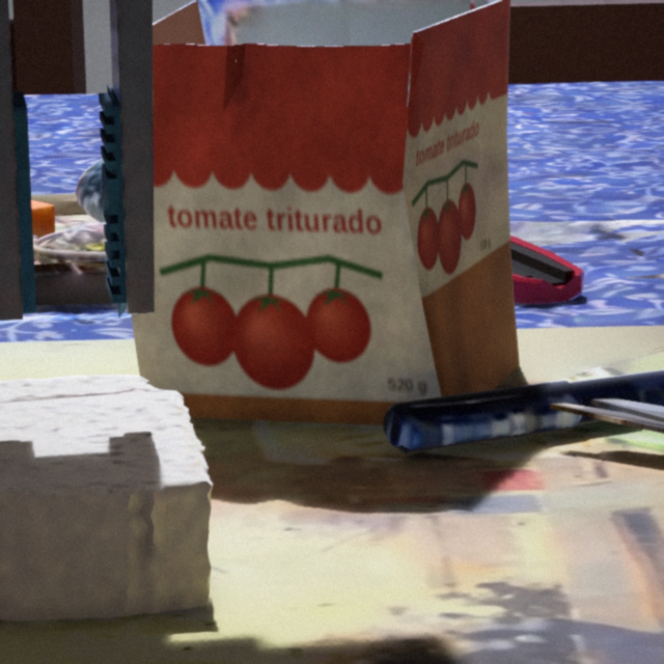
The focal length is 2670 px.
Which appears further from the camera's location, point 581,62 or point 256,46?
point 581,62

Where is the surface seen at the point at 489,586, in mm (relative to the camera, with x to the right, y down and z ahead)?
(34, 55, 578)

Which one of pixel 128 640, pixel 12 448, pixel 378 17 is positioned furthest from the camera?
pixel 378 17

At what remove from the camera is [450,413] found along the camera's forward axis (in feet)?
2.213

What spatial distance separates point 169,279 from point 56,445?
11.6cm

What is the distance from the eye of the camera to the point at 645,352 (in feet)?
2.549

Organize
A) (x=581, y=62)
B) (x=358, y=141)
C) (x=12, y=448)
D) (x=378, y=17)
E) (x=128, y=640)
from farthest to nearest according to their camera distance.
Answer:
1. (x=581, y=62)
2. (x=378, y=17)
3. (x=358, y=141)
4. (x=12, y=448)
5. (x=128, y=640)

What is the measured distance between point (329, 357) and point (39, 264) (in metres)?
0.218

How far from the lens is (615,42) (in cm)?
164.4

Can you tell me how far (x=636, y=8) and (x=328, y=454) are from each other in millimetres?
1005

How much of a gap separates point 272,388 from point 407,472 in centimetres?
5.9

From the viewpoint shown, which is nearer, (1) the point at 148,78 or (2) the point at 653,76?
(1) the point at 148,78

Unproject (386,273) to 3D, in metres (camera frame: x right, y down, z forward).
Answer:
(0.014, -0.015, 0.686)

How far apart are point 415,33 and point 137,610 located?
0.179 m

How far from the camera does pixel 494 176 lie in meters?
0.735

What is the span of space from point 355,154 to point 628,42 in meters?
0.994

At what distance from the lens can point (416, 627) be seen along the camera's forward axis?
21.82 inches

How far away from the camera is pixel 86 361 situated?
0.780 metres

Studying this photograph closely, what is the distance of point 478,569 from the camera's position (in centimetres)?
59.0

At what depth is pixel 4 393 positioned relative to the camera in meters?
0.639

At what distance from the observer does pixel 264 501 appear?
2.107 ft

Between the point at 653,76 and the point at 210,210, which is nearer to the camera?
the point at 210,210

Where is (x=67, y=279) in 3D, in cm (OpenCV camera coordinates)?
(-8.5, -1.7, 85.8)
